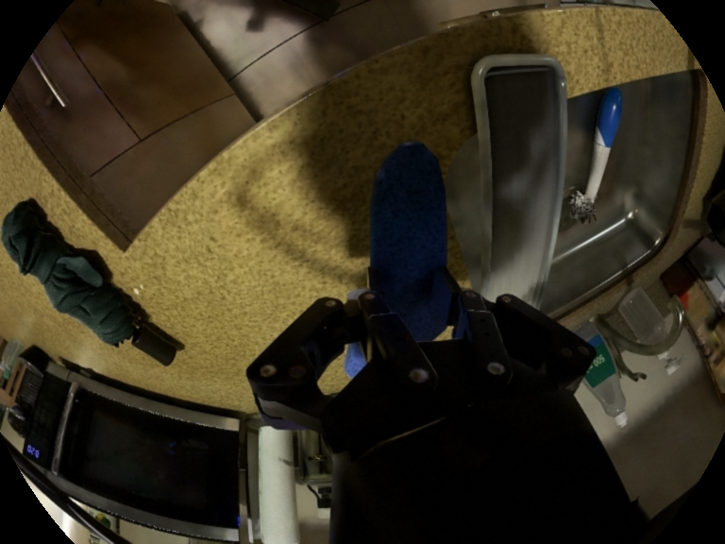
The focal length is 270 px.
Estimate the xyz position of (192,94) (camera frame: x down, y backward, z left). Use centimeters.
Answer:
(-40.0, -44.1, 38.6)

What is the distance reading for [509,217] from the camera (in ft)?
0.764

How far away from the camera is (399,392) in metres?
0.075

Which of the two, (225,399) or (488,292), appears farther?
(225,399)

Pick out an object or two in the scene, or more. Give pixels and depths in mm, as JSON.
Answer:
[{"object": "translucent bottle", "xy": [645, 331], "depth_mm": 346}, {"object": "black microwave", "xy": [184, 492], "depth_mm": 310}, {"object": "white paper towel roll", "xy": [267, 502], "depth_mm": 393}, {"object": "dark green folded umbrella", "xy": [61, 283], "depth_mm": 157}, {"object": "metal tray", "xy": [522, 145], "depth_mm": 182}, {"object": "cabinet door", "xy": [155, 93], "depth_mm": 325}]

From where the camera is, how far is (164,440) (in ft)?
1.189

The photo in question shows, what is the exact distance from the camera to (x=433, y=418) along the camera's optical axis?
6.7 cm

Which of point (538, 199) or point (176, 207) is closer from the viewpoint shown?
point (176, 207)

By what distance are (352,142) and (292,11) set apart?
0.912 m

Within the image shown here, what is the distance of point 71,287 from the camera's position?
16.6 cm

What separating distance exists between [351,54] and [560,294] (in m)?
0.958

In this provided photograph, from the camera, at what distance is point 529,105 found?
0.516 feet

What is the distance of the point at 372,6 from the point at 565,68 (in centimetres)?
88.5

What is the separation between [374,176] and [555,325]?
0.511ft

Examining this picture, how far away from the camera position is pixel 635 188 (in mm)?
390

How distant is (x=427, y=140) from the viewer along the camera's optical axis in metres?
0.179

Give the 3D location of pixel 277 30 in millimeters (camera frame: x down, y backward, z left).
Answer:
(-814, -635, 288)

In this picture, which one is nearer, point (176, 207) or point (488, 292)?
point (176, 207)
